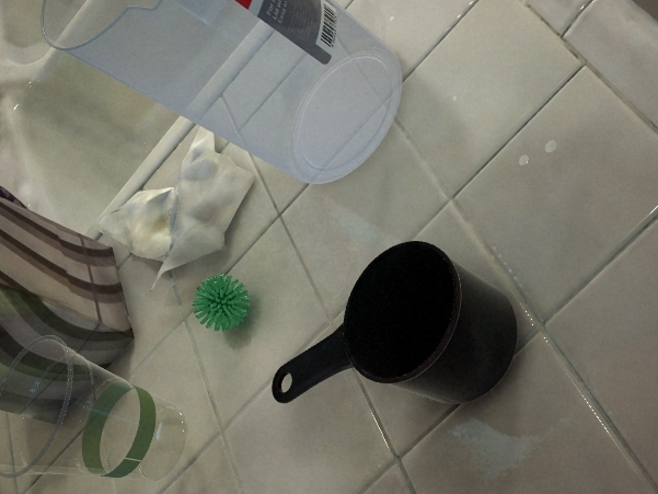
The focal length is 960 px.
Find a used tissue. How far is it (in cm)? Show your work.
Pixel: (139, 225)
Edge pixels: (127, 248), (166, 188)
Size in pixels = √((166 − 127)² + (248 − 188)²) = 72 px
Physical size ≈ 5.7 cm
Distance = focal length × physical size / size in pixels = 960 × 5.7 / 72 = 76.0 cm
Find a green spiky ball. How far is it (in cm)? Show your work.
Pixel: (228, 311)
Edge pixels: (193, 310), (249, 296)
Size in pixels = √((249 − 193)² + (310 − 296)²) = 58 px
Physical size ≈ 4.0 cm
Distance = focal length × physical size / size in pixels = 960 × 4.0 / 58 = 66.2 cm
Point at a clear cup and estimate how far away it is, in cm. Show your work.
Pixel: (59, 386)
Edge pixels: (85, 476), (88, 360)
Size in pixels = √((88 − 85)² + (476 − 360)²) = 116 px
Physical size ≈ 7.6 cm
Distance = focal length × physical size / size in pixels = 960 × 7.6 / 116 = 62.9 cm
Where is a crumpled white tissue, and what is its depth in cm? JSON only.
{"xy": [212, 206], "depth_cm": 73.3}
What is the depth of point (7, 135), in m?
1.08
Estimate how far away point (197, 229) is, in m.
0.71
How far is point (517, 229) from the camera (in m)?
0.54
